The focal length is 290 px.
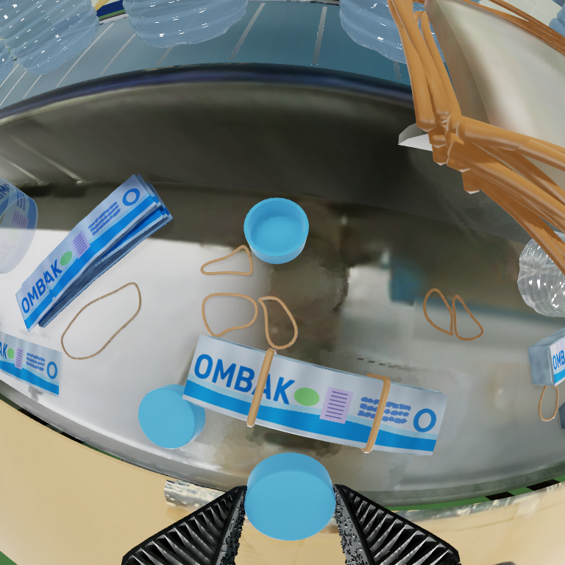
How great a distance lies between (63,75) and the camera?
0.374 feet

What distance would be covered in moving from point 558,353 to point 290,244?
18.2cm

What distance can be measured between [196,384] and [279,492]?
5.6cm

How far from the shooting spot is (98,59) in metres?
0.12

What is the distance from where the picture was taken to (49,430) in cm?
24.4

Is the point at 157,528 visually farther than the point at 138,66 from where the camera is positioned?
Yes

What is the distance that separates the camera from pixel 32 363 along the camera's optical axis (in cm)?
14.6

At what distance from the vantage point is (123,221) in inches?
6.01

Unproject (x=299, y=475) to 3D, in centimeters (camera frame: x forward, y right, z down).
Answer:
(8.3, 0.6, 6.4)

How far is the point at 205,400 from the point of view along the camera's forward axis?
113mm

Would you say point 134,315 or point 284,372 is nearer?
point 284,372

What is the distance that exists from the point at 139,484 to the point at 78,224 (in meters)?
0.26

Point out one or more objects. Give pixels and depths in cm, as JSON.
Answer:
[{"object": "loose blue cap", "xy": [302, 483], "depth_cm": 8.2}, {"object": "banded strip pack", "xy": [403, 411], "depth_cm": 10.9}, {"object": "label", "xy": [26, 365], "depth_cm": 14.6}, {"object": "rubber band", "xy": [203, 309], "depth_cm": 15.3}]

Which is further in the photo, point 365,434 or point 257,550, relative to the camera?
point 257,550

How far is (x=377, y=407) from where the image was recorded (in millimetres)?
110

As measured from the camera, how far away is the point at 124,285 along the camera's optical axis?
15.8 cm

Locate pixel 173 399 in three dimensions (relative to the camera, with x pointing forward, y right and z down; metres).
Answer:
(0.128, -0.053, 0.057)

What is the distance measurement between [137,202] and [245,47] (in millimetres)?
105
